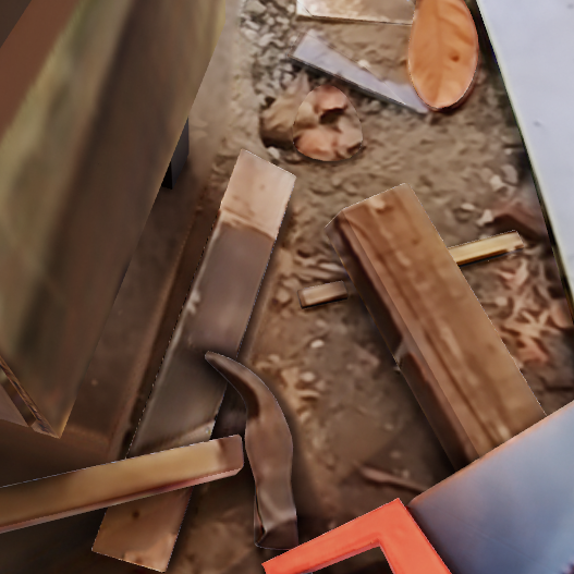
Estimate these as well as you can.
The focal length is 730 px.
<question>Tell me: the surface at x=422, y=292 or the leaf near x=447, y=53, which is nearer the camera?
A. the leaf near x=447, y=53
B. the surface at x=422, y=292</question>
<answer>B</answer>
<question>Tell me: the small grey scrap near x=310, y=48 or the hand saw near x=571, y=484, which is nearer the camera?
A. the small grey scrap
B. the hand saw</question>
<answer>B</answer>
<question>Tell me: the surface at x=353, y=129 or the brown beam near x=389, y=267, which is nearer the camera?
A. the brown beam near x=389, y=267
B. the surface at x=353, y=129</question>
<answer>A</answer>
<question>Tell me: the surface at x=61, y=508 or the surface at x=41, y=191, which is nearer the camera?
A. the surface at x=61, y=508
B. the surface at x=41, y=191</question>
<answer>B</answer>
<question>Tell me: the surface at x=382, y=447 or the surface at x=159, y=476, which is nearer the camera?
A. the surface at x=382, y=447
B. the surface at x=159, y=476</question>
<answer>B</answer>
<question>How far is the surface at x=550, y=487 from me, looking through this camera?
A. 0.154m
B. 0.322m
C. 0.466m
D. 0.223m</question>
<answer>C</answer>
